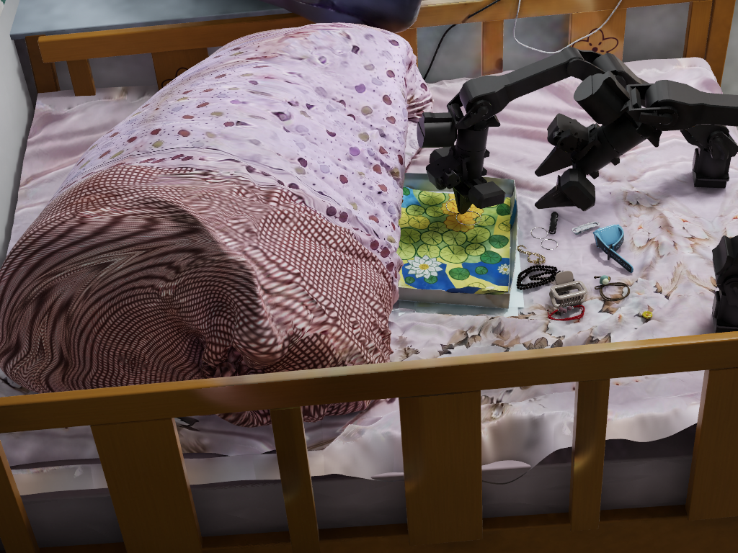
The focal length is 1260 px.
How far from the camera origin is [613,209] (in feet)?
8.185

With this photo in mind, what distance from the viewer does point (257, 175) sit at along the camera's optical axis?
2072mm

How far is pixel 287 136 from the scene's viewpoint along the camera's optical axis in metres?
2.198

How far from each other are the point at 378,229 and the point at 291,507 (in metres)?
0.504

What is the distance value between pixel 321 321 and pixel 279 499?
31.5cm

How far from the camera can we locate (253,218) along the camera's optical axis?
76.01 inches

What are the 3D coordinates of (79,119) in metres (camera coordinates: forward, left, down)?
(2.743, 0.629, -0.342)

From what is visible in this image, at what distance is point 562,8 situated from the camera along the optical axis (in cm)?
274.8

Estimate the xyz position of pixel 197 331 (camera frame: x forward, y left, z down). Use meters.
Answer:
(1.971, 0.269, 0.086)

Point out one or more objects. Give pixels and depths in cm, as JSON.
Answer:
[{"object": "black bead necklace", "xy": [554, 271], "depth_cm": 234.8}, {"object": "blue smart watch", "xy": [616, 231], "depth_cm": 240.6}]

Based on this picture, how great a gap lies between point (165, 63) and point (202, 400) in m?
1.135

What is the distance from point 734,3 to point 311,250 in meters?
1.319

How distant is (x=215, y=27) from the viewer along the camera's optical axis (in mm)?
2707

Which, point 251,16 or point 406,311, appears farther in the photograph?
point 251,16

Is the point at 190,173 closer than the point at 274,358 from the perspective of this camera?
No

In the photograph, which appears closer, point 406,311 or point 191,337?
point 191,337

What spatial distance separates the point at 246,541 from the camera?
2063 mm

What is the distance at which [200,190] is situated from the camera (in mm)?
1956
